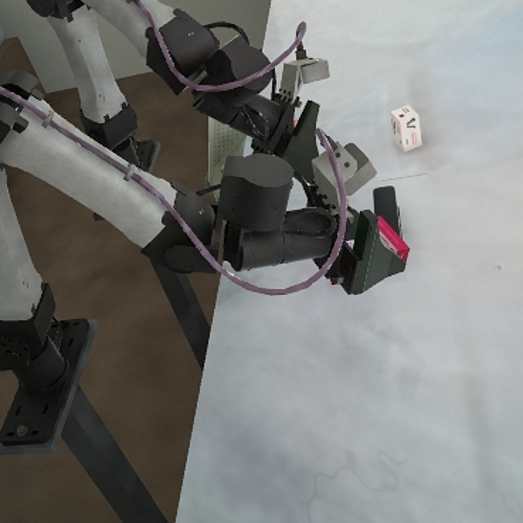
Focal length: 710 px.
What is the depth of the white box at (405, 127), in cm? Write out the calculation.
Real size ~ 6.8 cm
Edge pixels: (403, 107), (409, 150)
Size in the image = sqrt((409 - 403)**2 + (150 - 107)**2) = 43 px
Depth = focal length * real size / size in the image = 710 * 6.8 / 43 = 112.3 cm
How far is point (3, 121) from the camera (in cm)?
64.6
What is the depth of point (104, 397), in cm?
173.6
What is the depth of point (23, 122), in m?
0.665
